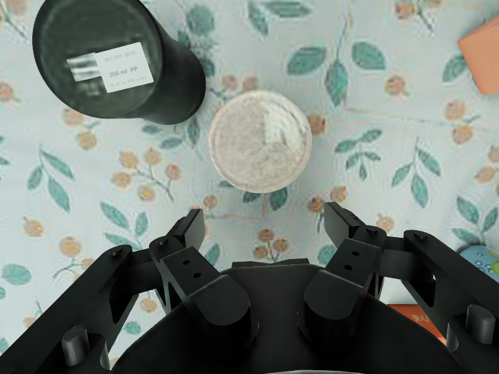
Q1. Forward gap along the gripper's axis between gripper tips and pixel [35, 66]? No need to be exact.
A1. 9 centimeters

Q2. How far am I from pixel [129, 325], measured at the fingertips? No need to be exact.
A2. 28 centimeters

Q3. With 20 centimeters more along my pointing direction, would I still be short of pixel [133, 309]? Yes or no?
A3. no

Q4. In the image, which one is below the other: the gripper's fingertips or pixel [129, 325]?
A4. pixel [129, 325]

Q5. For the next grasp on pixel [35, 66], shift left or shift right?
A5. left

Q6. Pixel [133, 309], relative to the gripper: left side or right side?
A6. left

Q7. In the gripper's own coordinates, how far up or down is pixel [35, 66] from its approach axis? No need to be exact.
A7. up by 13 centimeters

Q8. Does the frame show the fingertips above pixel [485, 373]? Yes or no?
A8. yes

